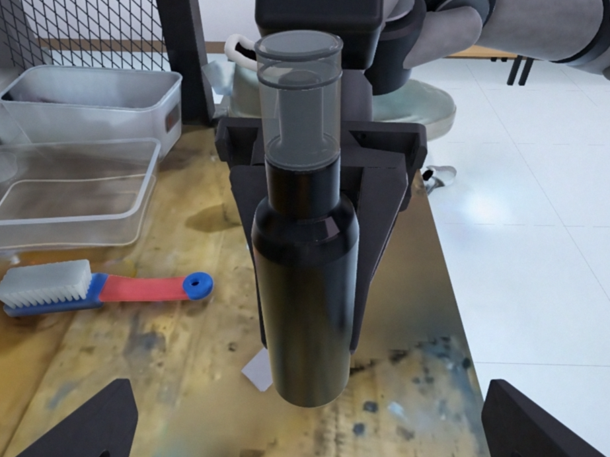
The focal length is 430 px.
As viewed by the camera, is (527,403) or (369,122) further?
(369,122)

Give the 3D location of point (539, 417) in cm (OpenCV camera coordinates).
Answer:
(4.6, 3.7, 8.4)

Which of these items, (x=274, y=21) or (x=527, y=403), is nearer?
(x=527, y=403)

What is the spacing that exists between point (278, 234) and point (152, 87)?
0.43 meters

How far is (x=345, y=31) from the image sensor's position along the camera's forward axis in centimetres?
13.7

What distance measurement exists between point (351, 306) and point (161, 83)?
1.397 feet

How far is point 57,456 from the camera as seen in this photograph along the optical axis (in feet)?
0.24

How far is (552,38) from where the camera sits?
32.2cm

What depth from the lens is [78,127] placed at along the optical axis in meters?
0.45

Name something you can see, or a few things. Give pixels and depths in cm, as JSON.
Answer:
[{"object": "black spray bottle", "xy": [299, 335], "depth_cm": 15.7}, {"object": "clear plastic box", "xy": [48, 208], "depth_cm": 42.4}, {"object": "red blue scrub brush", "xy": [22, 298], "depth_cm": 31.8}]

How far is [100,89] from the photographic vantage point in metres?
0.51

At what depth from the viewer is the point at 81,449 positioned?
0.267 feet

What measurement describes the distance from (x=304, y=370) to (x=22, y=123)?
1.449ft

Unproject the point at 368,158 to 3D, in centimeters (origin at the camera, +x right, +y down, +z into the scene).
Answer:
(2.9, -3.2, 19.3)

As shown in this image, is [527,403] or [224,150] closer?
[527,403]

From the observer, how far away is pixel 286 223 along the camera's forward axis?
13.1 cm

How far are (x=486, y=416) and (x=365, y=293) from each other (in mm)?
82

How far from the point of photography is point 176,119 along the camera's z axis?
48.6 cm
